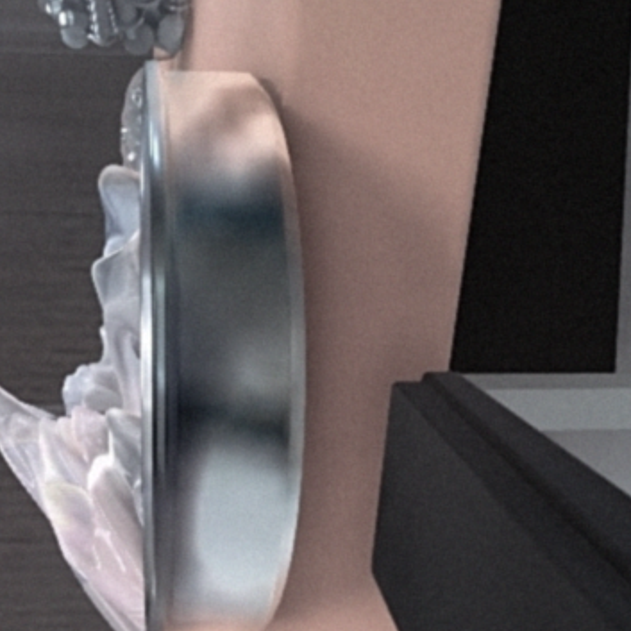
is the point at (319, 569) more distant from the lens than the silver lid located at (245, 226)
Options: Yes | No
Yes
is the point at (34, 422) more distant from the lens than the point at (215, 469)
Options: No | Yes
Yes
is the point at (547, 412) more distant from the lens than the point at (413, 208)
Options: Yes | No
Yes
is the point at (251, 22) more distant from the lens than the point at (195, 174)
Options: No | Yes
Yes
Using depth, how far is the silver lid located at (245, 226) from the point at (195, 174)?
8 millimeters
